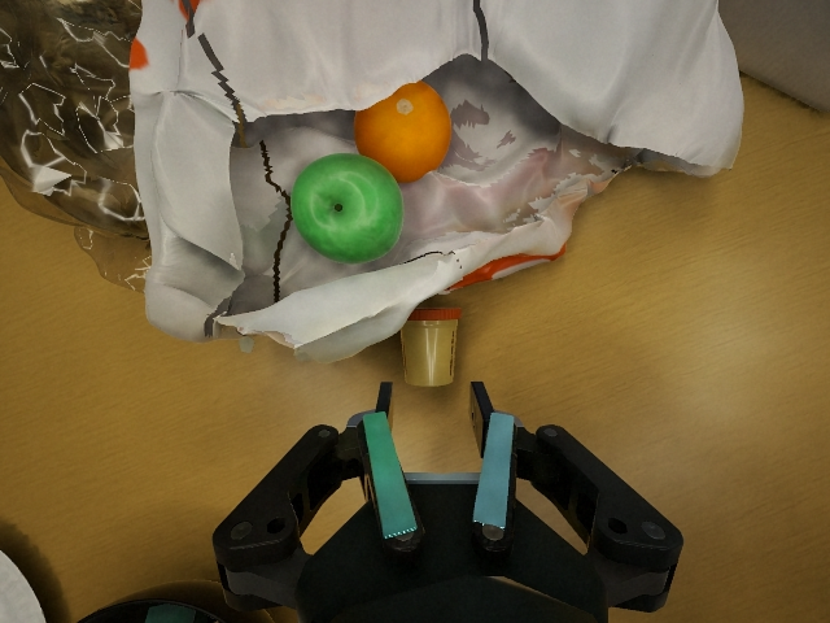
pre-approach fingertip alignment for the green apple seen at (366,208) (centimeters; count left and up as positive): 4, 10
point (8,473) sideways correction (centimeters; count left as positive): 34
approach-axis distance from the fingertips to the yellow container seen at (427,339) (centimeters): 5
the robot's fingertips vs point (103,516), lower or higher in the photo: higher
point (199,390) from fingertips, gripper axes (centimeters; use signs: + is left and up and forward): 19, -4, 8
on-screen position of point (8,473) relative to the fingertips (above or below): below
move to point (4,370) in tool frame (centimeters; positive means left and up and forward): 35, -3, 9
